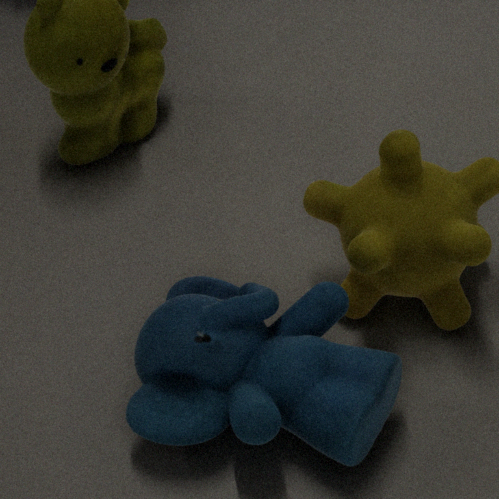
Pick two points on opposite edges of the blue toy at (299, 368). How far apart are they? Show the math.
True span: about 9.0 cm
Opposite edges: (134, 349), (400, 381)
Span in the image = sqrt((400 - 134)^2 + (381 - 349)^2) = 268 px
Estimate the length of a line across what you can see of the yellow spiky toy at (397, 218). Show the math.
True span: about 6.0 cm
Opposite edges: (388, 294), (409, 131)
Span in the image = sqrt((409 - 388)^2 + (294 - 131)^2) = 164 px
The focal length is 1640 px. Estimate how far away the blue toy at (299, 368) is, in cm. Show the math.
Distance from the camera = focal length * true span / span in the image = 1640 * 9.0 / 268 = 55.1 cm
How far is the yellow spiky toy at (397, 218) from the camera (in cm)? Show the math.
Distance from the camera = focal length * true span / span in the image = 1640 * 6.0 / 164 = 60.0 cm
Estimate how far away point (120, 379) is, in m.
0.58
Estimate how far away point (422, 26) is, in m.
0.75
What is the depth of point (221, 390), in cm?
54.6
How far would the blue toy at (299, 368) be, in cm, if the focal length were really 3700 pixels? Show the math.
Distance from the camera = focal length * true span / span in the image = 3700 * 9.0 / 268 = 124.3 cm
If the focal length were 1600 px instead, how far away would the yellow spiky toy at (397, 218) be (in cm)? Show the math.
Distance from the camera = focal length * true span / span in the image = 1600 * 6.0 / 164 = 58.5 cm
